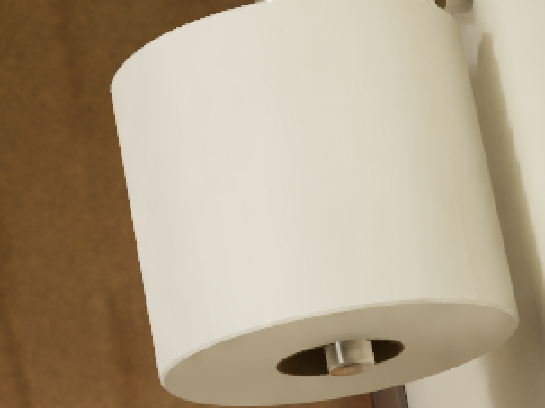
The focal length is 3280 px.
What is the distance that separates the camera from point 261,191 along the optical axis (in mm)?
1017

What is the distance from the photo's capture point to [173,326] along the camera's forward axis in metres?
1.035

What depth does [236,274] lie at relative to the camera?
3.332 feet

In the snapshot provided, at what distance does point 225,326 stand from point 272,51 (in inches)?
3.47

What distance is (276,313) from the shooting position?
1007mm

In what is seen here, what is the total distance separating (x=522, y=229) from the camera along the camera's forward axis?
1.073 m

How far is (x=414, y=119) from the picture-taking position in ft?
3.387

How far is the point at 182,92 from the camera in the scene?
40.86 inches

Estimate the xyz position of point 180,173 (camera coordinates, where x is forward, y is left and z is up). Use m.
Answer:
(1.035, 0.029, 0.010)

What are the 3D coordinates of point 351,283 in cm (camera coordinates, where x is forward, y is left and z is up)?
(100.6, -2.4, -2.4)

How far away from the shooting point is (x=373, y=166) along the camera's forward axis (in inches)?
40.13

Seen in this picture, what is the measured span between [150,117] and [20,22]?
1.824ft

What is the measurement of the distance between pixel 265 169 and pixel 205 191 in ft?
0.070

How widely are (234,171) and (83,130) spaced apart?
56.2 centimetres
